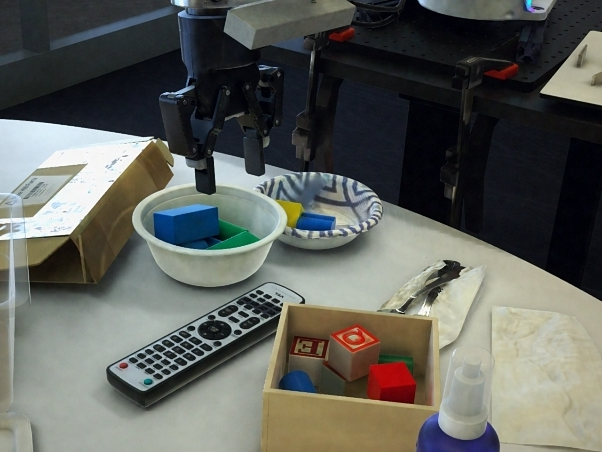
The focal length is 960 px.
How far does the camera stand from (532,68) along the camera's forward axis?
1.125m

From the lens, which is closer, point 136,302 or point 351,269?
point 136,302

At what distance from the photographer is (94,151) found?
1.107m

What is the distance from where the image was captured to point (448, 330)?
903 mm

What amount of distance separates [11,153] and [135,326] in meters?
0.433

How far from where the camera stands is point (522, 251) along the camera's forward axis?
8.557 feet

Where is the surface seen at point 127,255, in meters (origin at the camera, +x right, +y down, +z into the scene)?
(-0.183, 0.031, 1.011)

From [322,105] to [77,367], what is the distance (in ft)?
1.686

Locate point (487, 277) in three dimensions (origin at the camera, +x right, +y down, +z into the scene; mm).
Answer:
(196, 54, 1011)

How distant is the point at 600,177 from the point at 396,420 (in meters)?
1.539

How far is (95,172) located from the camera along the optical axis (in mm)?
1043

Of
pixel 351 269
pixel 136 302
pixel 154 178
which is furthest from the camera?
pixel 154 178

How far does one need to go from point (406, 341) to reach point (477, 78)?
0.355 metres

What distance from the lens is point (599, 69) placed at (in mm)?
1116

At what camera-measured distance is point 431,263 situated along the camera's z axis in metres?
1.030

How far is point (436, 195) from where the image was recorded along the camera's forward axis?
1.292m

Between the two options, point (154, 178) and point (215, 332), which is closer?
point (215, 332)
